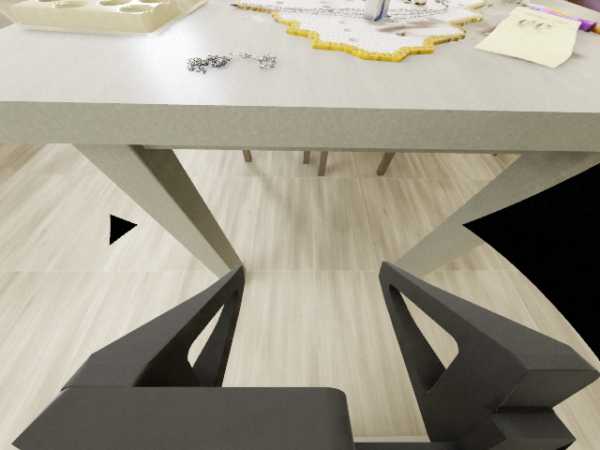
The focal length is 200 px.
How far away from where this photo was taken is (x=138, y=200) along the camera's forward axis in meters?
0.374

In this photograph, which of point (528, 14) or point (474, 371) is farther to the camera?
point (528, 14)

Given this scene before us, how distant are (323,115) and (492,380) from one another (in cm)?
18.9

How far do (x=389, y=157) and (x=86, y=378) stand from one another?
133.4 centimetres

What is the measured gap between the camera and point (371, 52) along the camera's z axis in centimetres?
22.9

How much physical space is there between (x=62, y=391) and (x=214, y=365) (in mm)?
57

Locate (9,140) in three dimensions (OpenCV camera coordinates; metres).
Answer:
(-0.286, -0.084, 0.193)

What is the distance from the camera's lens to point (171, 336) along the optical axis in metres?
0.061

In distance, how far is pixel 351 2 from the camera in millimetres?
356

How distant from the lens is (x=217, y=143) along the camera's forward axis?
7.82 inches

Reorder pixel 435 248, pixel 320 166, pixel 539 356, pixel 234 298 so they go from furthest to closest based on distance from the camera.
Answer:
pixel 320 166 → pixel 435 248 → pixel 234 298 → pixel 539 356

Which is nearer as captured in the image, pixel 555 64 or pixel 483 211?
pixel 555 64

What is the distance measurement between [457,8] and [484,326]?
554 mm

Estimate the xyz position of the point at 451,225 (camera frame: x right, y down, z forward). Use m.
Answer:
(0.434, 0.001, 0.561)

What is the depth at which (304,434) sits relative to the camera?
0.132 feet

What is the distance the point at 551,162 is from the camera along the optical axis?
0.342 meters

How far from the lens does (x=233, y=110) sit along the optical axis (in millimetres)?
171
